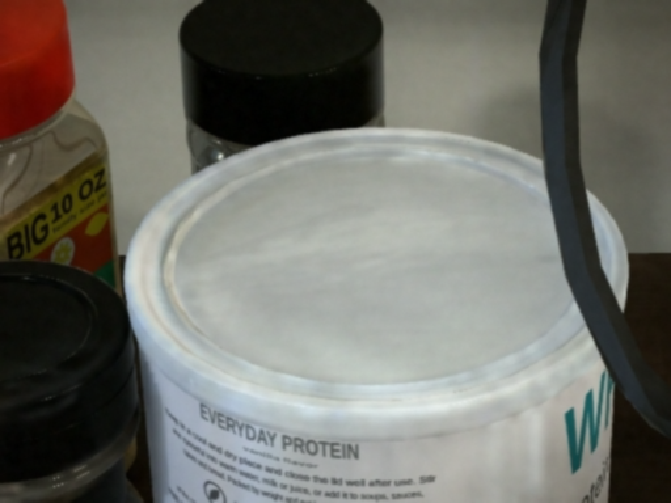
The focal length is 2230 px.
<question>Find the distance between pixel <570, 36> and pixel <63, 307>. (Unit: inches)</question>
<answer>The distance is about 7.0 in.</answer>
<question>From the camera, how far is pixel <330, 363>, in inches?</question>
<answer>About 17.1 in from the camera.</answer>
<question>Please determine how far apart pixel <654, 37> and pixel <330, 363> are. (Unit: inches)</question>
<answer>Roughly 15.2 in.</answer>
